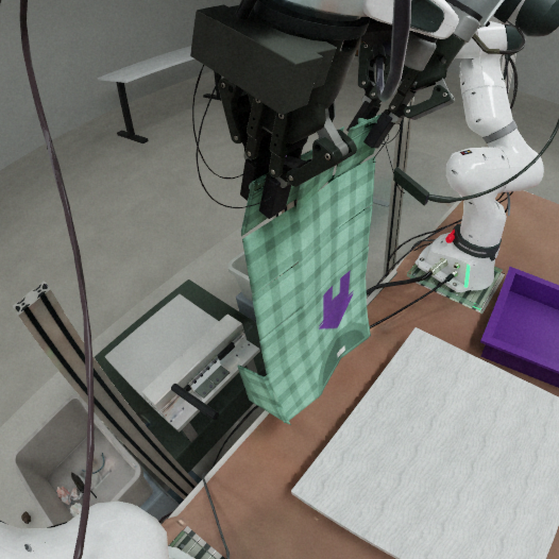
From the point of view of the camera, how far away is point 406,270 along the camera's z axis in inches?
44.00

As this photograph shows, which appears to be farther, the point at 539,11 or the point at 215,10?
the point at 539,11

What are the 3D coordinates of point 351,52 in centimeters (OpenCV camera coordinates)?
(3.9, -14.9, 23.6)

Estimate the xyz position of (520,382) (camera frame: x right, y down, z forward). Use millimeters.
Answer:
(490, 214, 715)

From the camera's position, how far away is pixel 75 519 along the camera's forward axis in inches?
12.86

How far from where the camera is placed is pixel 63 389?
73.54 inches

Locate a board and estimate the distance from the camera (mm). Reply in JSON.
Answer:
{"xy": [466, 509], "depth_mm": 554}

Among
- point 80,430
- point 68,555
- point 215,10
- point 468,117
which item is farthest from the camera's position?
point 80,430

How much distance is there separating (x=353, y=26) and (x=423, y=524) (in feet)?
2.224

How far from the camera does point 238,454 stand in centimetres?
78.1

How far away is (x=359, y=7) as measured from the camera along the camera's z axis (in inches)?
7.72

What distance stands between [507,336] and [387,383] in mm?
384

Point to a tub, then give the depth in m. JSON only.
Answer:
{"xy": [543, 337], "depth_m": 0.874}

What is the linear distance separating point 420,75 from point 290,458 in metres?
0.702

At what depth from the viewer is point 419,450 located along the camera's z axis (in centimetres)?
65.2

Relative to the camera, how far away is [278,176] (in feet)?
1.109

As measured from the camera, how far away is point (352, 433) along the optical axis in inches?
27.50

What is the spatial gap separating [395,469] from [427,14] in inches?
26.28

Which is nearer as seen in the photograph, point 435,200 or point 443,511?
point 435,200
